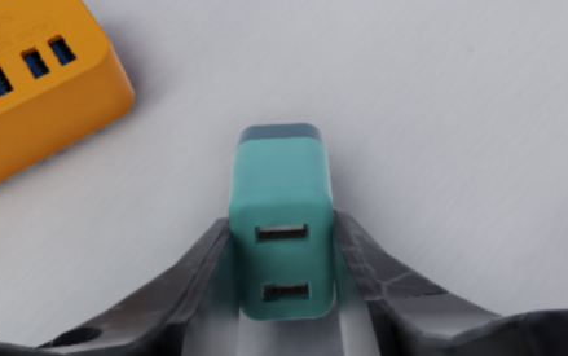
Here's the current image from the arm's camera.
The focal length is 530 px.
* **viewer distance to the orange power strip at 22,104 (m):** 0.174
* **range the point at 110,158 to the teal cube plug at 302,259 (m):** 0.099
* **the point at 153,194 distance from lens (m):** 0.193
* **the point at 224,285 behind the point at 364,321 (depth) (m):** 0.029
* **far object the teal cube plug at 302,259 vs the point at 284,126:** point at 284,126
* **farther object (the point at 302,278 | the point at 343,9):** point at 343,9
